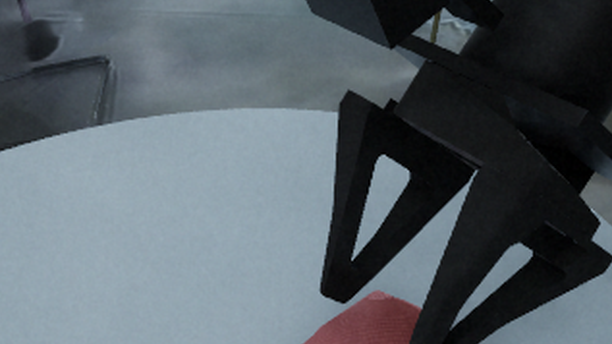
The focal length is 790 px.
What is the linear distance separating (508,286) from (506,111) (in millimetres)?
66

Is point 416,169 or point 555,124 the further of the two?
point 416,169

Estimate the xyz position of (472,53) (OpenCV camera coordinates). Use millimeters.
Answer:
(57, -40, 275)

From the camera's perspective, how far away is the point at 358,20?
0.739ft

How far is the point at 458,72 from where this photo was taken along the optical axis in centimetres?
26.9

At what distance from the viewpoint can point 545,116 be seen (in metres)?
0.24

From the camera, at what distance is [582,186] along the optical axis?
0.939ft

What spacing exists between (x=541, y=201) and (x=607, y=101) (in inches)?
2.12

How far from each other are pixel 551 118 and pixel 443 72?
48 millimetres

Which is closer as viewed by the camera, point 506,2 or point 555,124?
point 555,124

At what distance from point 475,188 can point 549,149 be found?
54 mm

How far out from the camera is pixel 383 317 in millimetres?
317

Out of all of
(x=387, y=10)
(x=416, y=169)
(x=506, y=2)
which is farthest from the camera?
(x=416, y=169)

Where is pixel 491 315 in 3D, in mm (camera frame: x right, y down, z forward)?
(65, 50, 272)

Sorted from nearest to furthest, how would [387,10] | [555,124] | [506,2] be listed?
[387,10] → [555,124] → [506,2]

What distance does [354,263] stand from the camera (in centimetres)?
31.5

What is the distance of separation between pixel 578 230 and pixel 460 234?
0.128 ft

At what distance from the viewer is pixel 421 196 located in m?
0.32

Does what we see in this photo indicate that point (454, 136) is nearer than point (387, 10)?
No

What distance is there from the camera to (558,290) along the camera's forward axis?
0.27 m

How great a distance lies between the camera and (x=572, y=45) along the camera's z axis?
0.26 metres

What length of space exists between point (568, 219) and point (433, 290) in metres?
0.05

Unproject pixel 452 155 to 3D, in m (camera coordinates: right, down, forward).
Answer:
(0.059, -0.006, 0.320)
